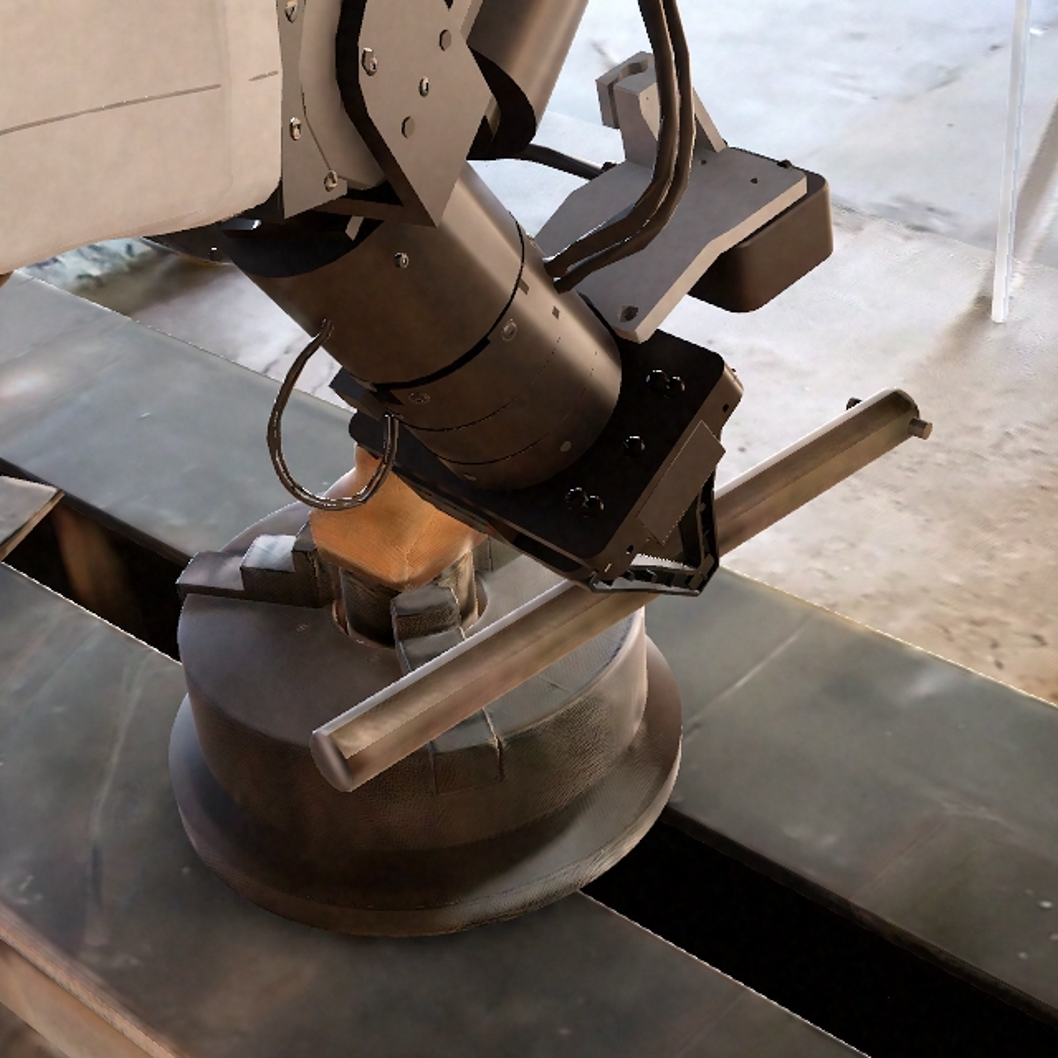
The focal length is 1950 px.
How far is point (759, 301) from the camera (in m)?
0.535
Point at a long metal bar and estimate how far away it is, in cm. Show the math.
Location: (544, 622)
Edge pixels: (464, 640), (500, 697)
Size in pixels = sqrt((500 - 464)^2 + (697 - 640)^2) = 67 px
True size: about 1.9 cm
Depth = focal length * true size / size in pixels = 1950 * 1.9 / 67 = 55.3 cm
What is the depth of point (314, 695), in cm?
71.0
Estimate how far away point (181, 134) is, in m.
0.343
